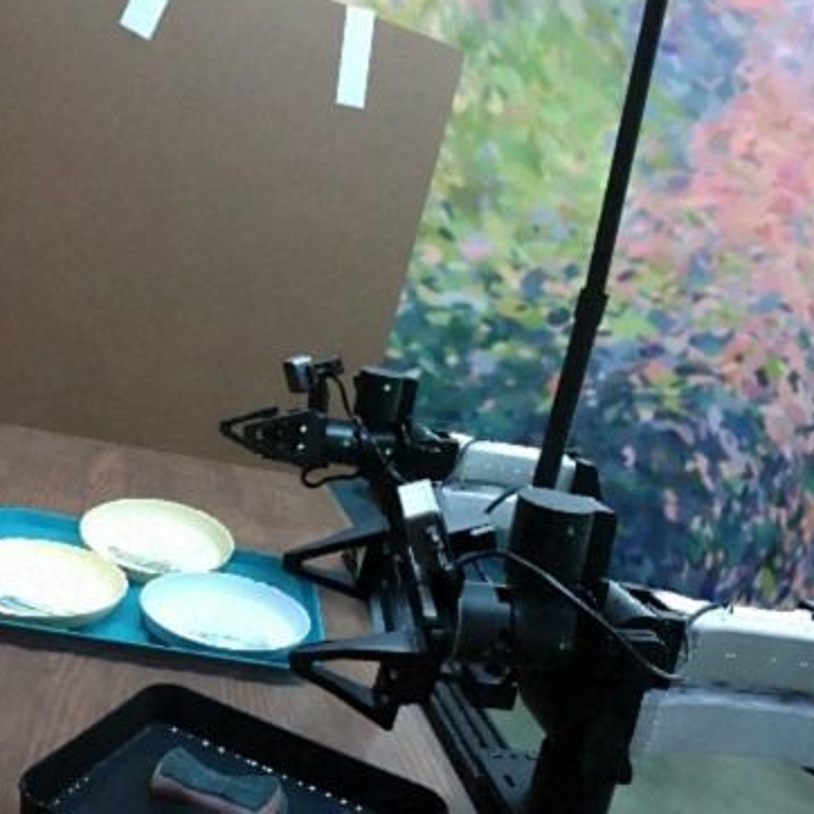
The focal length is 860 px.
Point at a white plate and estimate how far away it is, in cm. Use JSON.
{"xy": [248, 606], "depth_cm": 99.7}
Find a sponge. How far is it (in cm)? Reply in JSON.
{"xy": [181, 788], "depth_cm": 62.5}
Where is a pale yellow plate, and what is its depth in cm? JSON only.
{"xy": [82, 588], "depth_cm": 92.6}
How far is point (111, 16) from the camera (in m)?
1.409
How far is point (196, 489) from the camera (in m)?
1.400
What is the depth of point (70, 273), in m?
1.458
